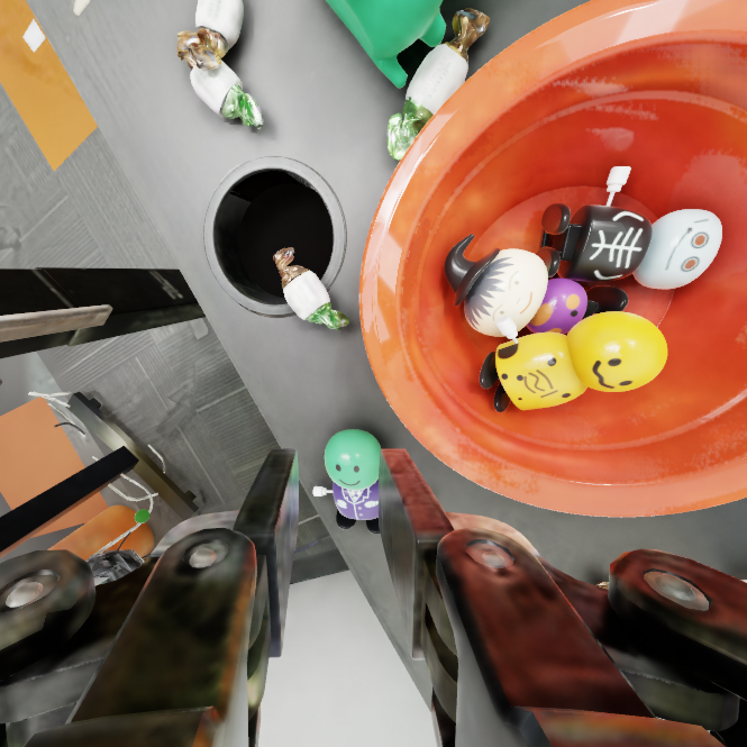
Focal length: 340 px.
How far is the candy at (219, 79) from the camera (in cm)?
17.0
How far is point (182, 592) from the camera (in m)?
0.04
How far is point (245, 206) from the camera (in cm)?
22.0
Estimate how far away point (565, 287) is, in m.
0.14
